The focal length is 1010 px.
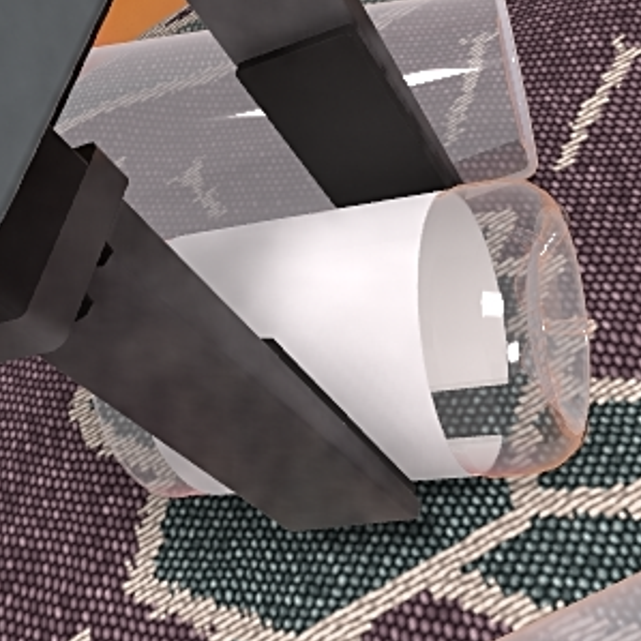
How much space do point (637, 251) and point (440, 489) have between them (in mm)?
77

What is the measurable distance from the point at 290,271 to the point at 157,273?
62mm

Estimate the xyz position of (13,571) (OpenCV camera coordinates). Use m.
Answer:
(-0.077, 0.064, 0.261)

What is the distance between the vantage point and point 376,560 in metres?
0.217

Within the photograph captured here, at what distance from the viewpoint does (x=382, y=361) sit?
186mm

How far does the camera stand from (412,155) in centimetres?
22.4

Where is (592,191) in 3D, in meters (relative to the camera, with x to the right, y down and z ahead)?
(0.071, -0.034, 0.261)

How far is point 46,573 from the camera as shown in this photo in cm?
25.6

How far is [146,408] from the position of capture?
167 mm

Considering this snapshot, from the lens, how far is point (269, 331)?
196mm

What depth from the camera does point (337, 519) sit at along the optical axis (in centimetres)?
19.4

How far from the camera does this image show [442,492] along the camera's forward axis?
22.1 cm

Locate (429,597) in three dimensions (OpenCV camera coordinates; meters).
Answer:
(0.023, 0.058, 0.206)

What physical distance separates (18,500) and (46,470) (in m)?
0.011

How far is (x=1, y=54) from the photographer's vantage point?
0.370ft
